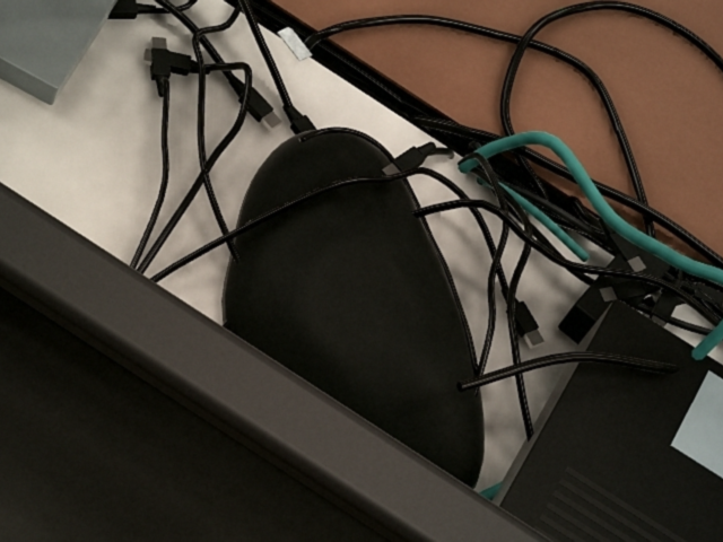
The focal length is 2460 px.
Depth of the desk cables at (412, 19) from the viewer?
Measured from the camera, the desk cables at (412, 19) is 1.58 meters away.
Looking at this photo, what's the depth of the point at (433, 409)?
From the viewpoint of this photo, the point at (433, 409) is 1.41 meters away.
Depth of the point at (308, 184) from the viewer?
The point at (308, 184) is at a depth of 1.46 meters.
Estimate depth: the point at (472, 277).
The point at (472, 277) lies at roughly 1.51 meters from the camera.
